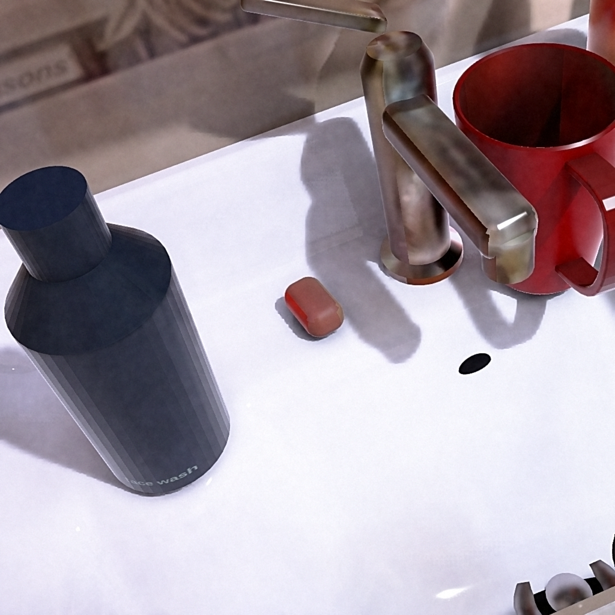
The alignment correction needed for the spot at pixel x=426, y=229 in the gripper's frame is 6.6 cm right and 6.6 cm down.
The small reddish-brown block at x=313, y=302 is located 28.6 cm from the end effector's fingertips.
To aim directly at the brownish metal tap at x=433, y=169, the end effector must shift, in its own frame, down.
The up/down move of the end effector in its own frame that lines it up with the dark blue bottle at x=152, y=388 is 8.4 cm down.
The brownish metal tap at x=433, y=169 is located 22.6 cm from the end effector's fingertips.
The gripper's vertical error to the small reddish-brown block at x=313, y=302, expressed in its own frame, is 10.0 cm down.
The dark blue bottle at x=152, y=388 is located 19.0 cm from the end effector's fingertips.
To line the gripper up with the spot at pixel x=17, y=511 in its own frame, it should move 13.3 cm left and 17.5 cm down.
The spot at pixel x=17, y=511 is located 29.5 cm from the end effector's fingertips.
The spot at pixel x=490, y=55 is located 30.5 cm from the end effector's fingertips.
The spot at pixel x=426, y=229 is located 30.0 cm from the end effector's fingertips.
